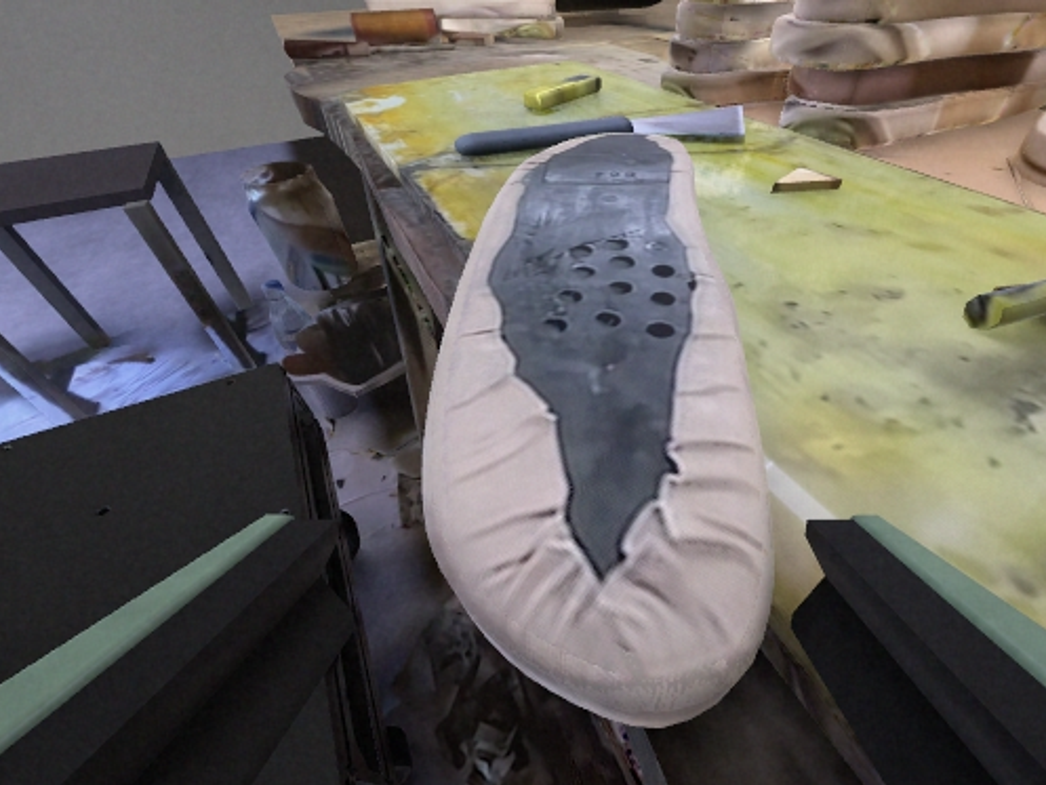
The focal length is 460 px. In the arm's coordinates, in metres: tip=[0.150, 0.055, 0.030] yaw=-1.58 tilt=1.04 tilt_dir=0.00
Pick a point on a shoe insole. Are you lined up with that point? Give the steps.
Shoe insole: at (539, 438)
Where the gripper would land, going straight down: (575, 559)
Offset right in the image ~ -0.007 m
Offset up in the image ~ 0.018 m
Image right, in the arm's axes = (cos(yaw), sin(yaw)) = (cos(-1.58), sin(-1.58)) = (-0.009, -1.000)
Image up, in the arm's axes = (-sin(yaw), cos(yaw)) = (1.000, -0.009)
Move = offset right * image right + offset up * image up = -0.007 * (-0.009, -1.000) + 0.018 * (1.000, -0.009) = (0.018, 0.007) m
Goal = tip + move = (0.150, 0.055) + (0.018, 0.007) = (0.168, 0.062) m
Length of the move = sqrt(0.018**2 + 0.007**2) = 0.019 m
Lined up (within 0.02 m)? 0.019 < 0.02, so yes
